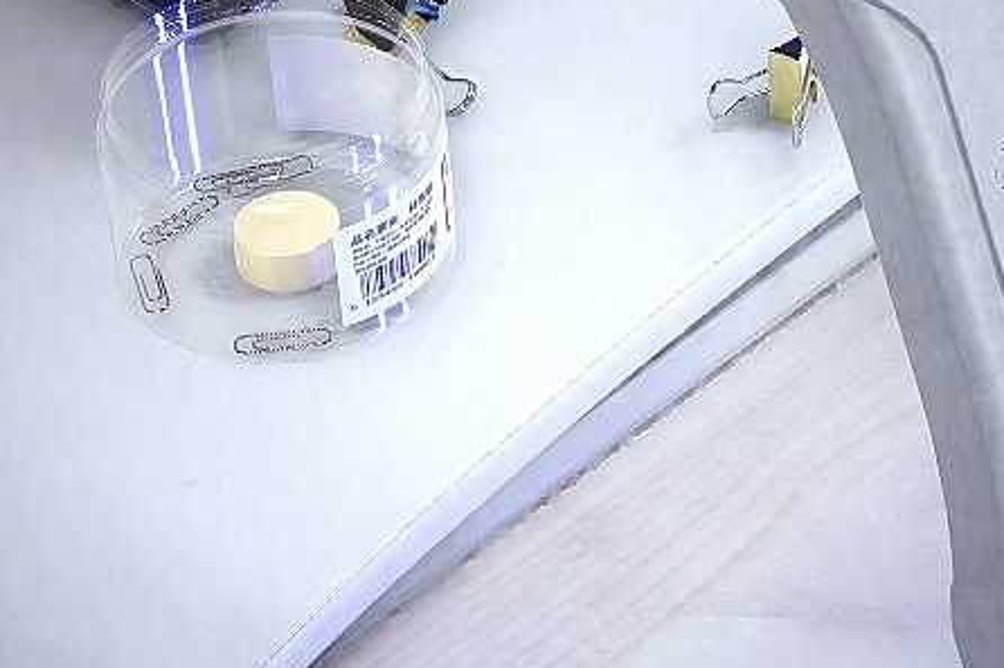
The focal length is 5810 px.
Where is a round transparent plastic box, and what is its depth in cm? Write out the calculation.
Position in the image: (275, 246)
Opposite edges: (103, 196), (447, 147)
Apparent size = sqrt((447 - 103)^2 + (196 - 147)^2) = 347 px
True size ≈ 10.0 cm
Depth = focal length * true size / apparent size = 5810 * 10.0 / 347 = 167.4 cm
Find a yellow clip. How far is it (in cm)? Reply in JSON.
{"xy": [791, 91], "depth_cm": 175.0}
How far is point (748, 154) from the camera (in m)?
1.75
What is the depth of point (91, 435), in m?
1.66
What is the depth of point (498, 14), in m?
1.81
